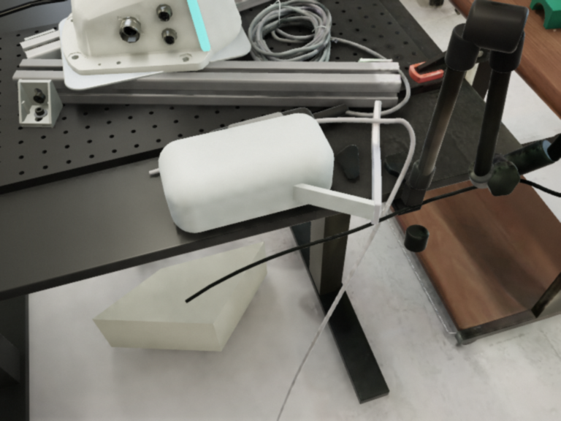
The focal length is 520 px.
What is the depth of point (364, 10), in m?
0.76
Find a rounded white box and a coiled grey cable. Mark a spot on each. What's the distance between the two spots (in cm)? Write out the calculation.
Rounded white box: pixel (226, 194), depth ≈ 48.0 cm
Coiled grey cable: pixel (314, 11), depth ≈ 71.0 cm
Difference across the image ≈ 27.7 cm
Depth difference = 71.0 - 48.0 = 23.0 cm
Distance = sqrt(difference across the image^2 + depth difference^2) = sqrt(27.7^2 + 23.0^2) = 36.0 cm
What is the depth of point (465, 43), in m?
0.40
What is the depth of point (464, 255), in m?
1.32
